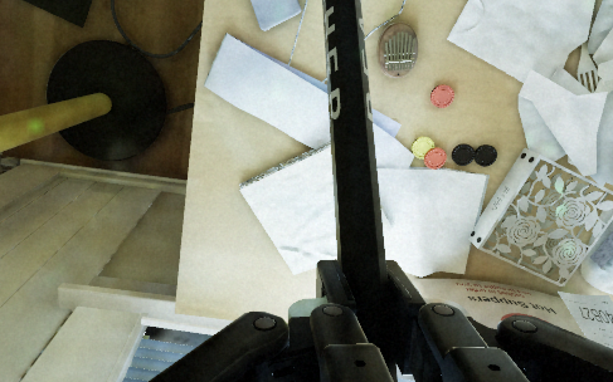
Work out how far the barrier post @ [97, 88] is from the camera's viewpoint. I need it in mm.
1290 millimeters or so.
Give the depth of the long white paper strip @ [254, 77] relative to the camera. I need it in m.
That's 0.617 meters.
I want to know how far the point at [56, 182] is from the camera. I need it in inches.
I'd say 51.3 inches.
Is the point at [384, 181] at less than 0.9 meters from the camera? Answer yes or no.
yes
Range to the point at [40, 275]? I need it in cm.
Estimated at 84.8 centimeters.
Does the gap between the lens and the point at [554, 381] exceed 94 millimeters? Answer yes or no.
yes
